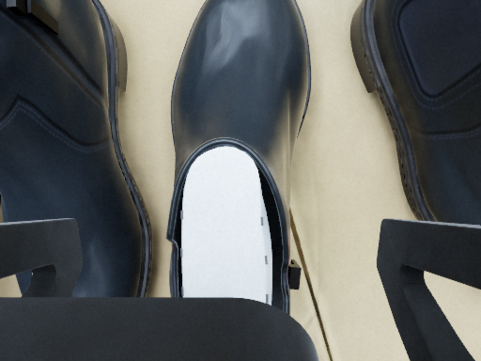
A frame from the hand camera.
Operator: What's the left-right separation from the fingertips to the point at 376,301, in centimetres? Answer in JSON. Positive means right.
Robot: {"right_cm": 10.1}
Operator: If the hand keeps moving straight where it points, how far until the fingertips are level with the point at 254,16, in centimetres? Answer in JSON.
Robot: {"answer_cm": 16.8}
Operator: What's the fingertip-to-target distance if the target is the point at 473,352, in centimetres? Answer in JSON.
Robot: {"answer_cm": 26.8}
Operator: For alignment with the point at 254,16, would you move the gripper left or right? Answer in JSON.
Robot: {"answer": "right"}
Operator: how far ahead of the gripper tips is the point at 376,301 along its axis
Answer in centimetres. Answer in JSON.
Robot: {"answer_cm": 14.8}
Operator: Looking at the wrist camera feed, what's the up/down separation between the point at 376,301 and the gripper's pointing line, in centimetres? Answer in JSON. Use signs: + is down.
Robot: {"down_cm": 12.3}
